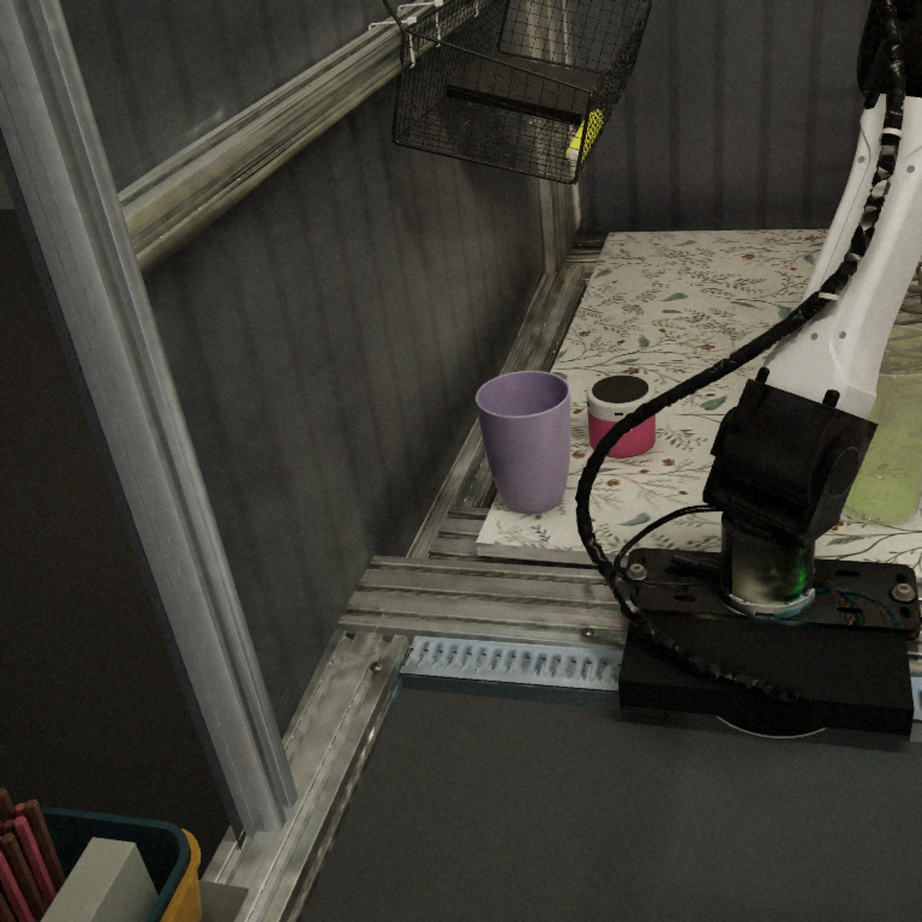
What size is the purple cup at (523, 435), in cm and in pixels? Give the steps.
Real span ≈ 12.1 cm
Edges: (521, 371), (527, 513)
Span in pixels = √((527 − 521)² + (513 − 371)²) = 142 px
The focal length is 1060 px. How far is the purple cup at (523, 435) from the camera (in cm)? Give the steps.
Depth = focal length × real span ÷ span in pixels = 1060 × 12.1 ÷ 142 = 90.3 cm
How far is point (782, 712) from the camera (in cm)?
67.1
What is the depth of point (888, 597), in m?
0.722
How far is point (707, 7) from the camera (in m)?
1.288
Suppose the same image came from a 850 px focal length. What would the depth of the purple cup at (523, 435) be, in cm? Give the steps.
Depth = focal length × real span ÷ span in pixels = 850 × 12.1 ÷ 142 = 72.4 cm
